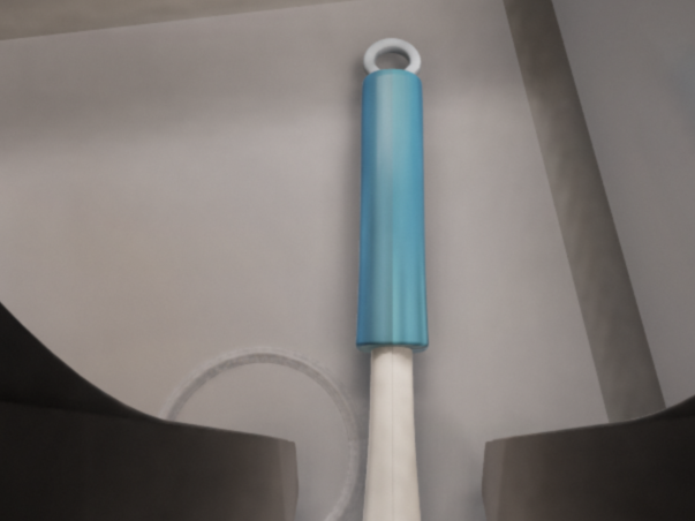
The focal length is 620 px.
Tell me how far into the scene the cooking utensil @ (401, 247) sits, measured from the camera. 4.7 inches
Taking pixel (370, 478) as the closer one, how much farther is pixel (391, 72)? 1.0 inches
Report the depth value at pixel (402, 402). 4.3 inches
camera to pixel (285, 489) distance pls 3.8 inches
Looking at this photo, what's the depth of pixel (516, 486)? 3.3 inches
